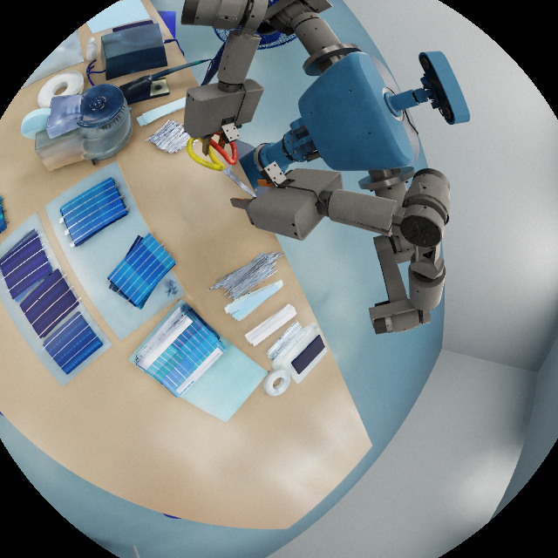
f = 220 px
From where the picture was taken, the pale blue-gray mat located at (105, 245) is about 43.7 cm away.
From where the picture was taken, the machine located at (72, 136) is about 25.7 cm away.
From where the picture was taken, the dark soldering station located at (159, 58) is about 36.0 cm away.
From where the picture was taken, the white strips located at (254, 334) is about 72.5 cm away.
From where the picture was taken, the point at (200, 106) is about 24.6 cm away.
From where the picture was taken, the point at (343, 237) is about 208.6 cm away.
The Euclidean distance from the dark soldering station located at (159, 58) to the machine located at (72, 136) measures 38.5 cm.
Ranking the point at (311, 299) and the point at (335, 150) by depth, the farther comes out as the point at (311, 299).
